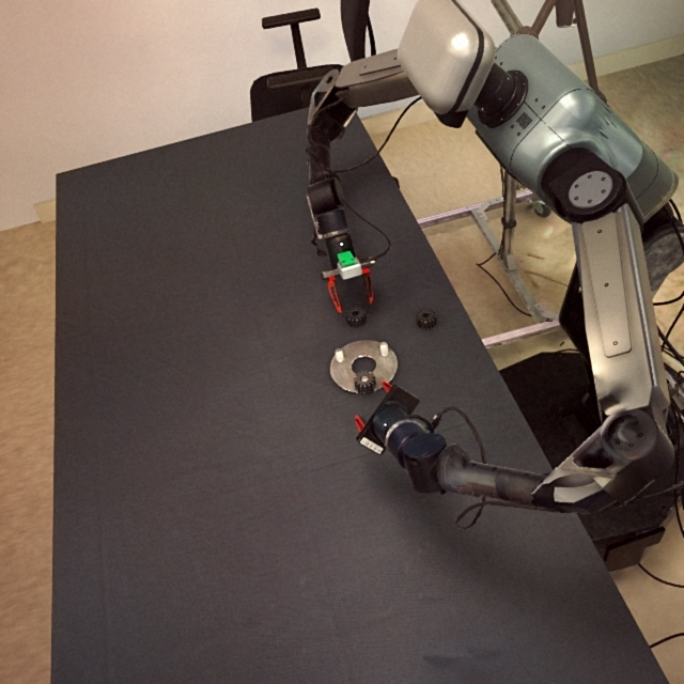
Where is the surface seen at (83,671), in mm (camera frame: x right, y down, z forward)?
(-406, 518, 1125)

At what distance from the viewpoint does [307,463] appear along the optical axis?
52.17 inches

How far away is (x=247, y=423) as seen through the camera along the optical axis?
1.403 metres

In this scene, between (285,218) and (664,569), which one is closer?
(285,218)

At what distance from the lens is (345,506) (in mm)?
1257

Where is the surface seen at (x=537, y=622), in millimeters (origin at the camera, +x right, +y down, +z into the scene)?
(296, 425, 1085)

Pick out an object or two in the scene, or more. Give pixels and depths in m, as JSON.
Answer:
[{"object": "silver carrier plate", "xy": [337, 371], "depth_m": 1.451}]

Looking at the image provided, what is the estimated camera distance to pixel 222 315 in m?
1.611

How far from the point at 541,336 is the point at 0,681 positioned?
204.6cm

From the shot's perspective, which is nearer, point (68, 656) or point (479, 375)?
point (68, 656)

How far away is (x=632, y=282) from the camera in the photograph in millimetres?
891

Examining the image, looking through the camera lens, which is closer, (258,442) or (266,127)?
(258,442)

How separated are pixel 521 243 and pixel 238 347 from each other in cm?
175.7

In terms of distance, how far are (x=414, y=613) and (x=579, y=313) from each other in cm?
83.6

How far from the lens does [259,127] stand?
2115mm

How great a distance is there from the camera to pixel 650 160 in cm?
108.8

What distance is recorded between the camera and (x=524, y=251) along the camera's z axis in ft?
9.562

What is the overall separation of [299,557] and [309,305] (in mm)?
594
